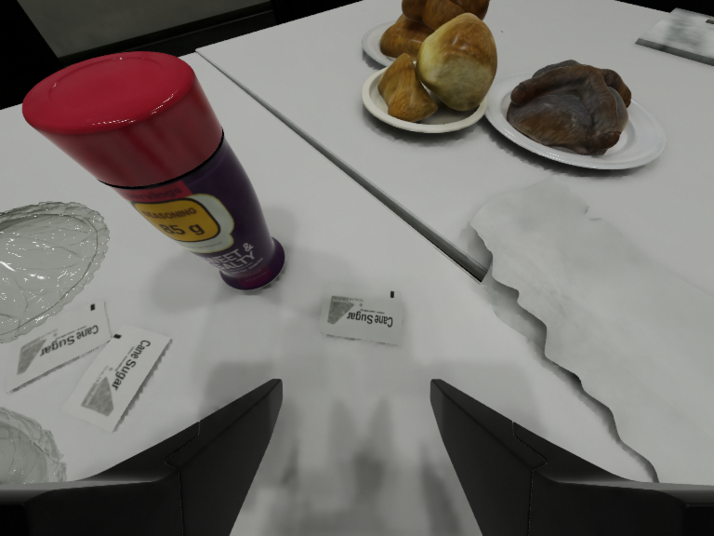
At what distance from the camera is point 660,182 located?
22.3cm

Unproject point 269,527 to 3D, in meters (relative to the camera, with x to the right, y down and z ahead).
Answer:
(-0.043, 0.126, 0.111)

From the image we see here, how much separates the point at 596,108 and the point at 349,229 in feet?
0.887

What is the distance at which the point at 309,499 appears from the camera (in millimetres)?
116

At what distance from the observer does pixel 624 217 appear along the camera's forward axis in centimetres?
20.3

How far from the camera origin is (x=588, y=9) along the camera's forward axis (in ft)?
1.468

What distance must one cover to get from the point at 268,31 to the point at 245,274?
0.483 m

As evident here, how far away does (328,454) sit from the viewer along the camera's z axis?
12.4 cm

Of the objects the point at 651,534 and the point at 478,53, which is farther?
the point at 478,53

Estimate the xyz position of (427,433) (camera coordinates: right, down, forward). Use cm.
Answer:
(4.0, 9.3, 12.9)

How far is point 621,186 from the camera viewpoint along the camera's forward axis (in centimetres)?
22.1

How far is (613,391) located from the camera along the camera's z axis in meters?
0.130

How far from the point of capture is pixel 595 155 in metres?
0.231

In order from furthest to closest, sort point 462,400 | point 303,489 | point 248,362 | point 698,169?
point 698,169
point 248,362
point 303,489
point 462,400

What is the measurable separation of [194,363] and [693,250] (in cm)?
38.6

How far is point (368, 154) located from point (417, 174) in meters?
0.057

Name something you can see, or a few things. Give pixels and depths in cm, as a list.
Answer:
- dark brown bread [598, 95]: 22.3 cm
- white sachet [339, 317]: 15.7 cm
- golden bread [461, 54]: 20.7 cm

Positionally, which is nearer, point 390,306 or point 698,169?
point 390,306
